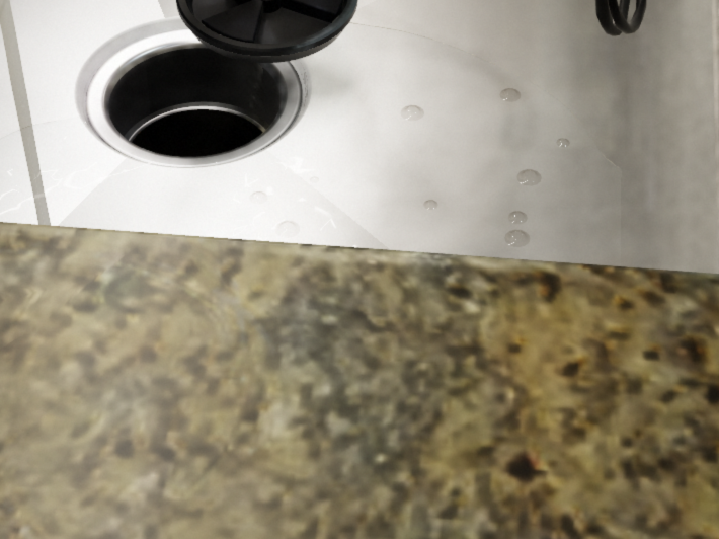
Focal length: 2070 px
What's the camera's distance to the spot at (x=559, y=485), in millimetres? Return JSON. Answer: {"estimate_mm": 668}
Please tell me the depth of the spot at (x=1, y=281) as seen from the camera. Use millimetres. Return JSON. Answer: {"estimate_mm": 735}
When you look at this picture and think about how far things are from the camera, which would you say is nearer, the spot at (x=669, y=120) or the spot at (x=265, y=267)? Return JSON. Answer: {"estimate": "spot at (x=265, y=267)"}
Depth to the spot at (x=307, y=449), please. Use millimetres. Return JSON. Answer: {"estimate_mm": 680}
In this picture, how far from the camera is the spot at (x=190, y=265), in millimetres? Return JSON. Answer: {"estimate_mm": 740}
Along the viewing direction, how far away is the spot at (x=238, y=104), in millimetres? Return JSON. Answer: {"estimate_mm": 1109}
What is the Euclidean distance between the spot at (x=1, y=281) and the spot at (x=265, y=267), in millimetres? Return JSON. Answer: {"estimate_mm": 94}
